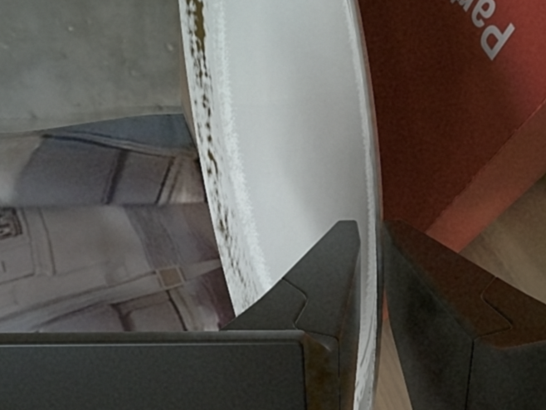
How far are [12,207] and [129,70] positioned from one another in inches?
9.13

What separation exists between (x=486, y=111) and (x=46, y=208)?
0.542 m

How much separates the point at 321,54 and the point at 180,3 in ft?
0.635

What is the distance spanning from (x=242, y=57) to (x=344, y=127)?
11.0 cm

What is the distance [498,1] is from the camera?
117 mm

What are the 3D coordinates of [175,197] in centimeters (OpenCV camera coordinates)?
(-11.7, -1.0, 60.9)

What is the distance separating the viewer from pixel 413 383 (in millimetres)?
82

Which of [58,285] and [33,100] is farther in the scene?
[33,100]

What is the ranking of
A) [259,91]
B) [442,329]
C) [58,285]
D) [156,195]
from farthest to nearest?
[156,195], [58,285], [259,91], [442,329]

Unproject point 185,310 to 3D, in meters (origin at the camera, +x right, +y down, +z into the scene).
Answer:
(-0.089, 0.109, 0.522)

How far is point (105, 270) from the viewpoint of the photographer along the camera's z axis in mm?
540

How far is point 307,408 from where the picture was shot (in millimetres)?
36

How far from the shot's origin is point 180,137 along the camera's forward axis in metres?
0.686

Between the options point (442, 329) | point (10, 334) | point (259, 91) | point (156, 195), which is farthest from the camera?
point (156, 195)

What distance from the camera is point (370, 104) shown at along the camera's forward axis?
0.263 ft

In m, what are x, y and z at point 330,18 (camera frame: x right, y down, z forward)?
(0.014, -0.045, 0.119)

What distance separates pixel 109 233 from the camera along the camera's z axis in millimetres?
574

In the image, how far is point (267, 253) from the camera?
0.241 metres

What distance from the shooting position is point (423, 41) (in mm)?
146

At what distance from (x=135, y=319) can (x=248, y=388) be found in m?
0.499

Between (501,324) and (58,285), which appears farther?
(58,285)

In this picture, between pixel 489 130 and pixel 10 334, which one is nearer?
pixel 10 334

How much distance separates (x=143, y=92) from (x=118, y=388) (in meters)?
0.712
